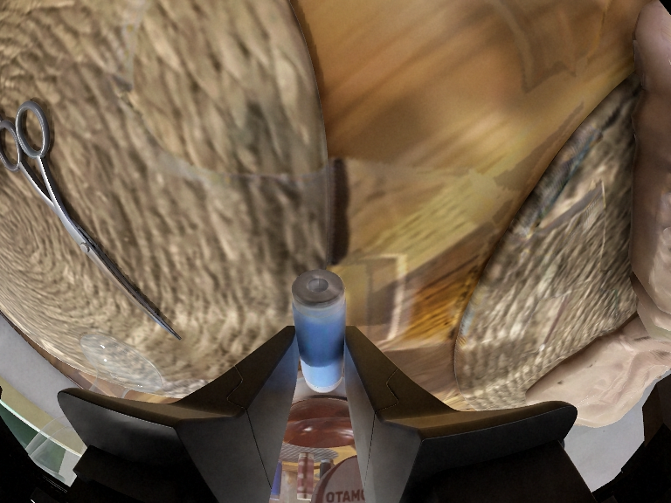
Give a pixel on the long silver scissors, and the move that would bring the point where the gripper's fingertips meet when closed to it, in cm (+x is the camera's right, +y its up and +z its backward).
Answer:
(51, 200), offset (-11.7, 5.4, 2.1)

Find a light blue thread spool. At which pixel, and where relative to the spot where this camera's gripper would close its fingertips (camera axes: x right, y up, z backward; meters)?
[314, 330], offset (0.000, 0.009, 0.020)

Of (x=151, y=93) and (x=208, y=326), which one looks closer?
(x=151, y=93)

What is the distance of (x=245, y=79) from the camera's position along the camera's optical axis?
0.069m

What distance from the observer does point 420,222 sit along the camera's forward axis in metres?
0.103

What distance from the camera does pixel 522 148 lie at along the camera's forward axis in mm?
84

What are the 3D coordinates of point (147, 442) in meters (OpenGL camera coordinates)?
(-0.028, -0.028, -0.031)

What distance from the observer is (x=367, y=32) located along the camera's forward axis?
0.066m

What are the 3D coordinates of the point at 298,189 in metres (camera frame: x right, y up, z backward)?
(-0.012, 0.020, -0.090)

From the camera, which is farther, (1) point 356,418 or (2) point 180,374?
(2) point 180,374

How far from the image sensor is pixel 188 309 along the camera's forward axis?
0.124 meters

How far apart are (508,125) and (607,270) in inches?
4.31

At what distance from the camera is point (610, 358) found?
136mm

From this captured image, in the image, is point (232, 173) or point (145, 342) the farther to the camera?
point (145, 342)

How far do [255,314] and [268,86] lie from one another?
0.306 feet

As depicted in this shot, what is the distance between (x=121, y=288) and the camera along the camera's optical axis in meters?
0.112

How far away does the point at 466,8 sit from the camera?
59 millimetres

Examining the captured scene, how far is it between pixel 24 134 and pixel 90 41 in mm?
57

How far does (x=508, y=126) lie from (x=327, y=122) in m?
0.061

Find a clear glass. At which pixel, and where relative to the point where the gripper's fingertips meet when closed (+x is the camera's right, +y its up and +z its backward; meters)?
[113,361], offset (-0.138, -0.039, -0.039)
